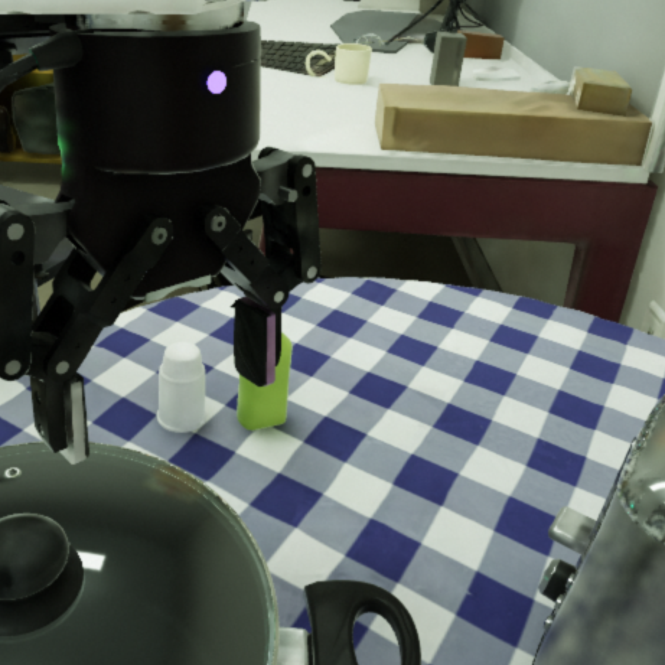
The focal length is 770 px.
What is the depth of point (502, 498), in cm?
60.6
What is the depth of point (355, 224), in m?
1.412
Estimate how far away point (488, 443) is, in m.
0.665
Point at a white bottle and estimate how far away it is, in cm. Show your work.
Position in the image: (181, 404)
Edges: (181, 342), (181, 432)
Apparent size = 432 - 342 = 90 px
Physical size ≈ 7.8 cm
Distance = focal length · physical size / apparent size = 770 · 7.8 / 90 = 66.7 cm
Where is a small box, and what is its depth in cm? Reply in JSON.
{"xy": [612, 85], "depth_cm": 134.1}
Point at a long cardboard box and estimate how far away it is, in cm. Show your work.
Position in the image: (496, 127)
Edges: (375, 115), (648, 133)
Apparent size = √((648 - 375)² + (133 - 115)²) = 274 px
Physical size ≈ 46.7 cm
Distance = focal length · physical size / apparent size = 770 · 46.7 / 274 = 131.2 cm
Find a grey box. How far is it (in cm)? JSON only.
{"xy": [442, 67], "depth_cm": 177.1}
